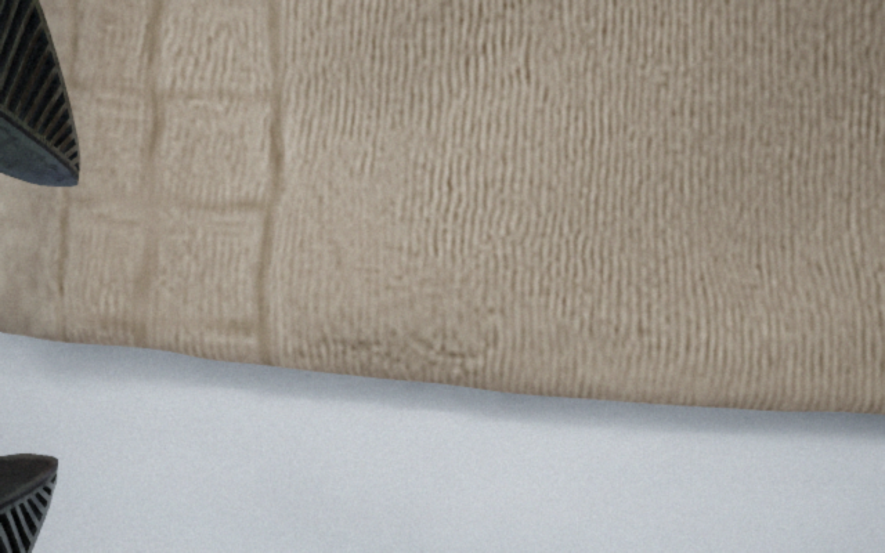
**Question:** Sideways, where's the surface at (x=523, y=68) compared to the fingertips in centimeters? Answer in a sentence.
**Answer:** The TCP must translate sideways to align with the surface at (x=523, y=68), by 9.0 cm right.

**Question:** What lateral offset separates the surface at (x=332, y=43) from the gripper's fingertips in centimeters? Answer in a sentence.
**Answer:** The horizontal offset in the image from the tool tip to the surface at (x=332, y=43) is 4.3 cm right.

**Question:** Are the gripper fingertips closer than 33 cm to the surface at (x=817, y=537)? Answer yes or no.
**Answer:** yes

**Question:** Would the gripper still be short of the surface at (x=523, y=68) after advancing 10 cm in the direction it points? Answer yes or no.
**Answer:** no

